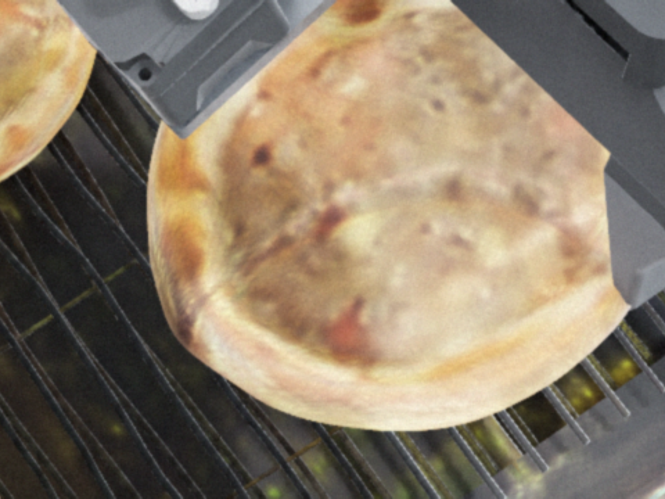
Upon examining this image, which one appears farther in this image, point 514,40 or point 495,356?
point 495,356

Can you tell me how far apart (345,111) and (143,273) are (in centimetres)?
16.3

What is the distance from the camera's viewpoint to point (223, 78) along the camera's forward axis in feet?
1.226

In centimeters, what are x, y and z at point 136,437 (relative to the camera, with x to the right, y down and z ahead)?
(-4.8, 4.6, 58.2)

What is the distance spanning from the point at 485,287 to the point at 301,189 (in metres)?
0.043

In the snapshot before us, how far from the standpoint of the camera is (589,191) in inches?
18.62

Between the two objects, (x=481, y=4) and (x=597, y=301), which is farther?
(x=597, y=301)

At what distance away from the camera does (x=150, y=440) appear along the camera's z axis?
2.098 feet

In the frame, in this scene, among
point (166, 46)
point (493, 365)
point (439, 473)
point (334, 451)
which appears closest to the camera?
point (166, 46)

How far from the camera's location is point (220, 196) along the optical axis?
1.576 feet

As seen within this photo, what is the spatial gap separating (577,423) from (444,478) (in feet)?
0.203

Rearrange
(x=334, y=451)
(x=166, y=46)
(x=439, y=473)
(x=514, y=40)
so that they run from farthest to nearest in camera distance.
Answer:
(x=439, y=473) > (x=334, y=451) > (x=514, y=40) > (x=166, y=46)

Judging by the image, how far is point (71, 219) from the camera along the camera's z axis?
0.666 metres

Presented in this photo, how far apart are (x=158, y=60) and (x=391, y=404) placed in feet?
0.408

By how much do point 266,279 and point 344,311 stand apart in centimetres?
1.7

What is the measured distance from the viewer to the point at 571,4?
393 millimetres

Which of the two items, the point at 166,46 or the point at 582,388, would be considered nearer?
the point at 166,46

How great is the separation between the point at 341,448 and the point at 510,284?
0.602 feet

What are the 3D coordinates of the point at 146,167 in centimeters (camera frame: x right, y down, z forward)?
(-5.3, -2.3, 67.4)

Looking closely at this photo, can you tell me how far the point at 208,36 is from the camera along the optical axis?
0.357m

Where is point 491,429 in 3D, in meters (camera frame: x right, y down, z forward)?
(0.039, 0.044, 0.588)

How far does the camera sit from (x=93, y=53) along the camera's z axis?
0.622 meters

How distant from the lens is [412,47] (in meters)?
0.487
